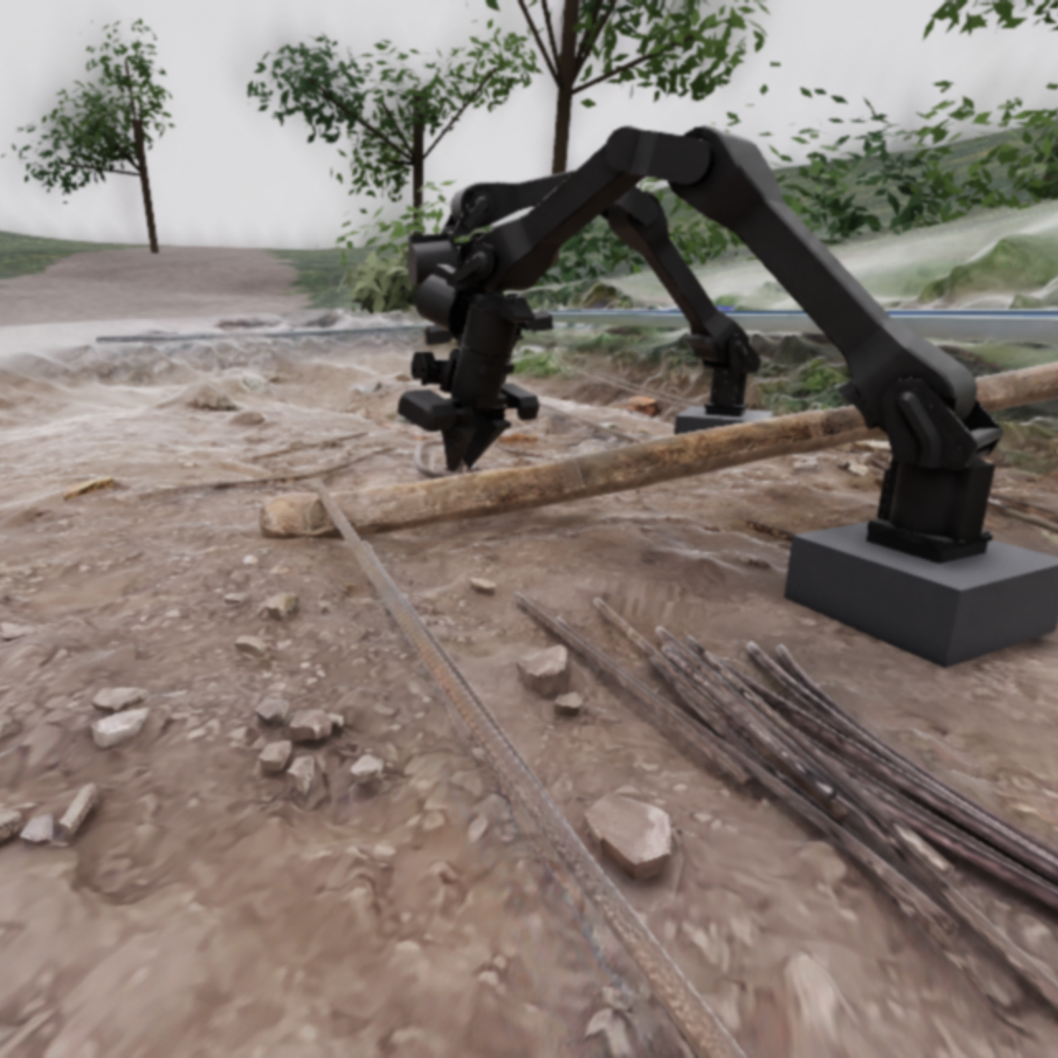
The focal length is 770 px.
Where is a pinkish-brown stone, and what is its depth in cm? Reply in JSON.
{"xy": [614, 822], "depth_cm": 36.8}
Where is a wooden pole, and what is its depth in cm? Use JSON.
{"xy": [483, 501], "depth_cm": 81.8}
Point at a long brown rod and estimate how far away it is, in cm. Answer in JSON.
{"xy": [615, 908], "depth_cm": 25.9}
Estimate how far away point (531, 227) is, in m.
0.792
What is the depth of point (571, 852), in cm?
28.7
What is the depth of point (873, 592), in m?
0.578
